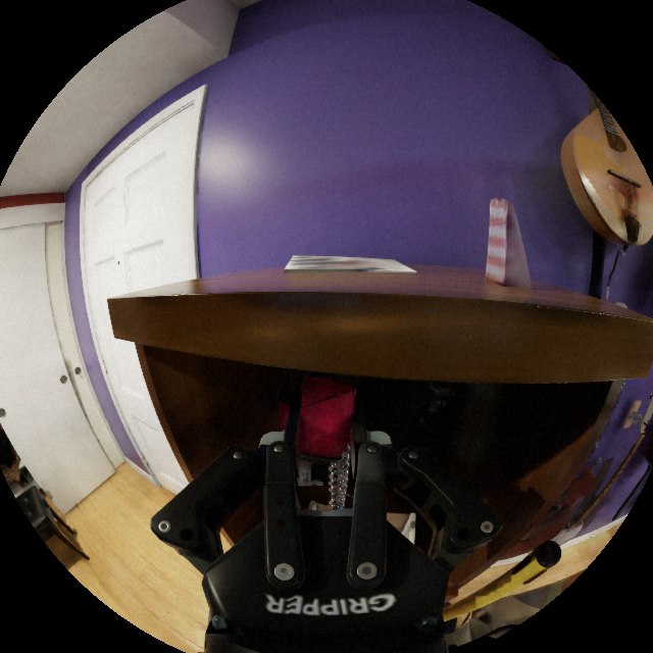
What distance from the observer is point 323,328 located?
0.091 m

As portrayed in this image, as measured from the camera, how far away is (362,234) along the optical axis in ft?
1.516

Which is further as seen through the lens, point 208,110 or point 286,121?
point 208,110

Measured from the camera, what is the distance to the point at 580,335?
2.42 inches

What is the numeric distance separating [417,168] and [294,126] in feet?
0.963

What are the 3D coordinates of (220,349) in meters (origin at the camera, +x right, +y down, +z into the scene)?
(-0.050, 0.011, 0.109)

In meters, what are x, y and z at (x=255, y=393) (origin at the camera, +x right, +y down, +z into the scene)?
(-0.104, 0.098, 0.340)

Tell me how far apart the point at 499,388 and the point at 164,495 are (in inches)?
80.95

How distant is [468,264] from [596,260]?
1.165ft

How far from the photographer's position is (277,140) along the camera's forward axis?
17.45 inches

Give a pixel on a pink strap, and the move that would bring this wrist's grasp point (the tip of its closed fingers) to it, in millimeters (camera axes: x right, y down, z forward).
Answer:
(332, 427), offset (3, 3, -20)

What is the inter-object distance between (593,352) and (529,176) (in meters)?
0.519

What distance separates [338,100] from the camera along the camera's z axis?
0.380m

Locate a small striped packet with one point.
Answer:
(506, 227)

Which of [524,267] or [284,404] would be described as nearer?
[524,267]

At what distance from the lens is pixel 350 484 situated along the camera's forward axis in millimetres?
387

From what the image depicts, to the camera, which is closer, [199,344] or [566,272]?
[199,344]

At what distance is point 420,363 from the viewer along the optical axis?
0.085 meters

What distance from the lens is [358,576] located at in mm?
44
